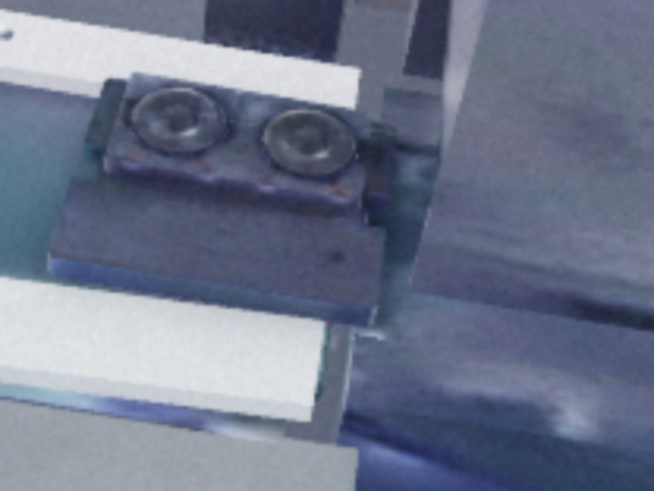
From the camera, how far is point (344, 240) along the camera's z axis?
0.627 metres

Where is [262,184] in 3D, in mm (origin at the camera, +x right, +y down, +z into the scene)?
(-31, -30, 631)

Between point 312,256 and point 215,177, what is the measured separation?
6.1 cm

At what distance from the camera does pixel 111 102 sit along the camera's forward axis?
66.6 centimetres

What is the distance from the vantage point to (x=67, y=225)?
2.007 feet

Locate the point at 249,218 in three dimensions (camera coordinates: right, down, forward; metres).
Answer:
(-0.037, -0.013, 0.628)

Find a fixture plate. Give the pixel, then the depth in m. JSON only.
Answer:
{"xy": [168, 247], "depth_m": 0.611}

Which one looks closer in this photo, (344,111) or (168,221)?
(168,221)

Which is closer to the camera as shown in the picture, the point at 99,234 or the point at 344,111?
the point at 99,234

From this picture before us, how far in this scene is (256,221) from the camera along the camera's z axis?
62.7 cm

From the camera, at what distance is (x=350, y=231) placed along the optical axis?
0.631m

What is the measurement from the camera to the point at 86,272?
23.81 inches

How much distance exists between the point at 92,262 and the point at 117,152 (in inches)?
2.42

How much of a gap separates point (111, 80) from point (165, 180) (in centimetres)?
7.5

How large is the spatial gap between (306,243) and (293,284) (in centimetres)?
2.6

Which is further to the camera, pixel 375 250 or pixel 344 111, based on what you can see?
pixel 344 111

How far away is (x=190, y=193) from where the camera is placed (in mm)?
634

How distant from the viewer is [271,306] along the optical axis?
60.9 centimetres
